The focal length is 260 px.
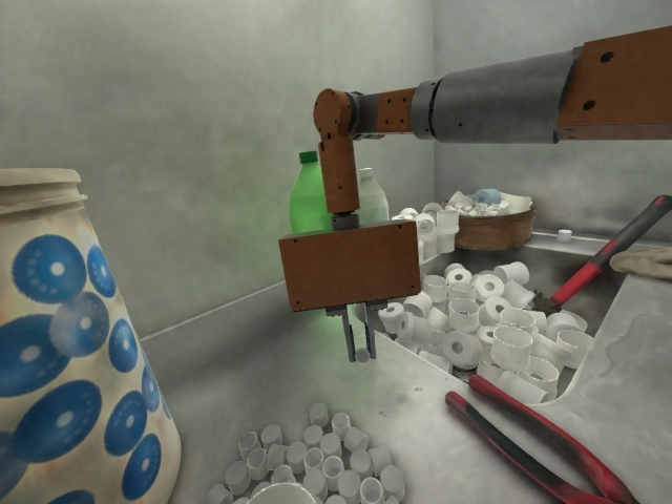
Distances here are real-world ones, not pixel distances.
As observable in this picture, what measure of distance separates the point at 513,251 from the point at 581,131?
639 mm

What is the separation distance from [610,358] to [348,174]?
0.40 m

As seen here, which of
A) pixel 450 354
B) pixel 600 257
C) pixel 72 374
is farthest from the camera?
pixel 600 257

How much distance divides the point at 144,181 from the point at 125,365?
38.8 centimetres

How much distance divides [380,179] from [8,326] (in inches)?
32.06

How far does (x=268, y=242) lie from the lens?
2.124 feet

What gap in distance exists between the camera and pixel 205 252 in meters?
0.56

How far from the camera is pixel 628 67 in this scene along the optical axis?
14.4 centimetres

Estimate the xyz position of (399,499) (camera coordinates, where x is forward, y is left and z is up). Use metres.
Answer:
(0.220, -0.054, -0.209)

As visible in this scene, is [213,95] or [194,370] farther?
[213,95]

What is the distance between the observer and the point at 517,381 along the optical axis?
0.41 m

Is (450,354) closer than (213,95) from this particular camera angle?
Yes

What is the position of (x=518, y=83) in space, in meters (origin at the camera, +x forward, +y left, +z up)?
(0.175, -0.122, 0.113)

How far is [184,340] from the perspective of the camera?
1.600 feet

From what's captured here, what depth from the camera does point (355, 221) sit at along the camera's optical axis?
30.0cm

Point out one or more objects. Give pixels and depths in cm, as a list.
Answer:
- white hollow cylinder (463, 311): 54.9 cm
- small white cylinder (393, 478): 22.5 cm

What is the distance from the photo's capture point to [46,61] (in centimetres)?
38.3

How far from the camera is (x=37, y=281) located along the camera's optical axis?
0.16 m
